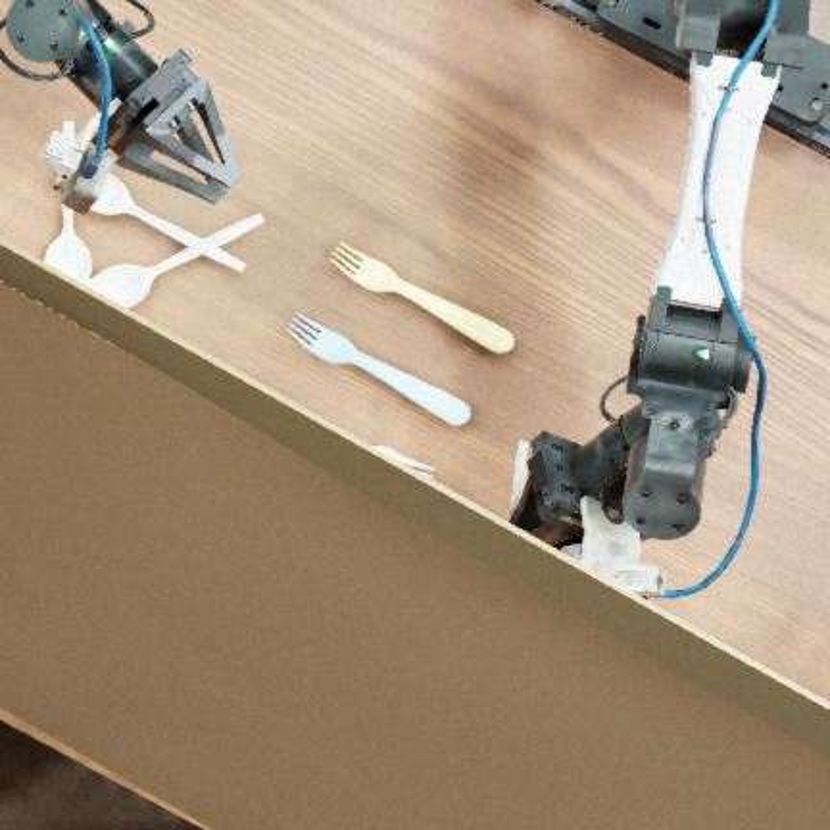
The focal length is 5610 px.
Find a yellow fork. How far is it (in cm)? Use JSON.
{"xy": [379, 273], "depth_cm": 443.0}
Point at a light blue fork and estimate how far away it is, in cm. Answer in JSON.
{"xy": [342, 352], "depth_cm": 439.9}
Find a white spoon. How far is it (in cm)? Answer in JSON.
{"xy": [108, 206], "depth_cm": 445.2}
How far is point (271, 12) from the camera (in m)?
4.53
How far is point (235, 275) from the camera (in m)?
4.43
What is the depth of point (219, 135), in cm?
425.6
